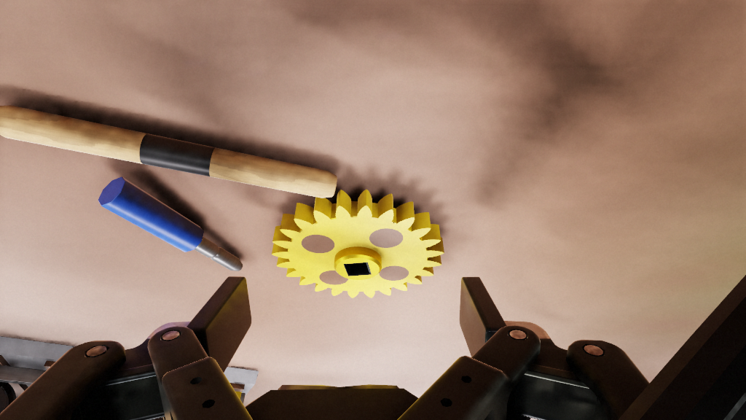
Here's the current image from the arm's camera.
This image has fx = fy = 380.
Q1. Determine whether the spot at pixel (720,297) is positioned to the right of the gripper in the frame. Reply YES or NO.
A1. YES

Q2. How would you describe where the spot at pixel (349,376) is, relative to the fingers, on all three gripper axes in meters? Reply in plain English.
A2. It needs 0.017 metres to the left, 0.167 metres down and 0.147 metres forward.

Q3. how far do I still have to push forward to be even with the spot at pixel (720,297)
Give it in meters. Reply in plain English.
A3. Close to 0.057 metres.

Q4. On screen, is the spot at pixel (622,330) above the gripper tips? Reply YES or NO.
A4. NO.

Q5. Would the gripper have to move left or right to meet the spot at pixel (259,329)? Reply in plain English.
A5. That's left.

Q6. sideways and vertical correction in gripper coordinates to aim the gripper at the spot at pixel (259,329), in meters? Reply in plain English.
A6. The sideways and vertical offset from the gripper's axis to the spot at pixel (259,329) is 0.074 metres to the left and 0.077 metres down.

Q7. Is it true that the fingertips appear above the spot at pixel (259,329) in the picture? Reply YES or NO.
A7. YES.

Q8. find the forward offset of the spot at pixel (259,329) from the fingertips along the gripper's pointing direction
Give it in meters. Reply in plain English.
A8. 0.083 metres forward.

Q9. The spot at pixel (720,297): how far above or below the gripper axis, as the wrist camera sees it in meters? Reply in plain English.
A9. You need 0.035 metres down.

